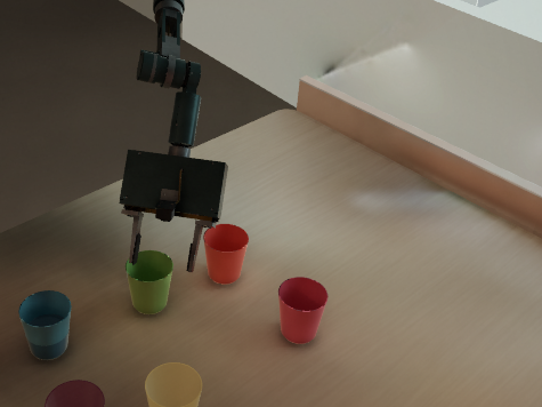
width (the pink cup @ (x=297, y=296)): 69 mm
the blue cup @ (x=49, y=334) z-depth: 1115 mm
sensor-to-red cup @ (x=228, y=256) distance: 1266 mm
